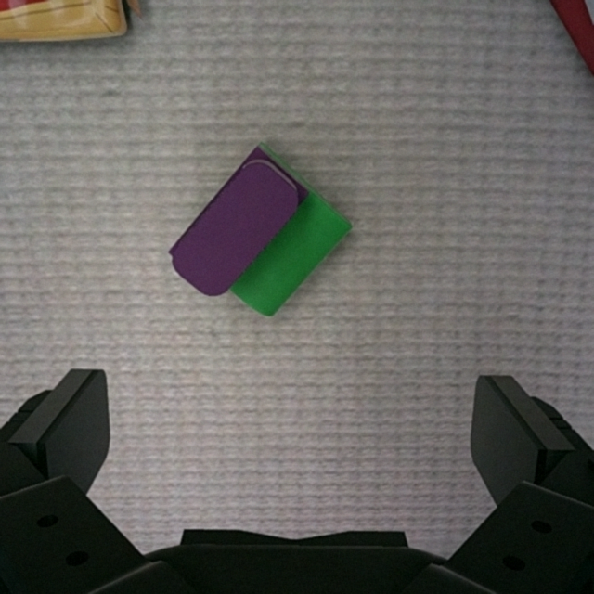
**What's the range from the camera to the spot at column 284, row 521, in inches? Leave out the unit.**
15.4

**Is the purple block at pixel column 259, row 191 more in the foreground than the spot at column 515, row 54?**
Yes

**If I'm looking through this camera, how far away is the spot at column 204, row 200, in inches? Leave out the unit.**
13.4

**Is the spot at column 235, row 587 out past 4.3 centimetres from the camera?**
Yes

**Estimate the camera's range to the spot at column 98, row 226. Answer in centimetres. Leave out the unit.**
34.3

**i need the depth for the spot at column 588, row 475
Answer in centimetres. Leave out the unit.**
10.1

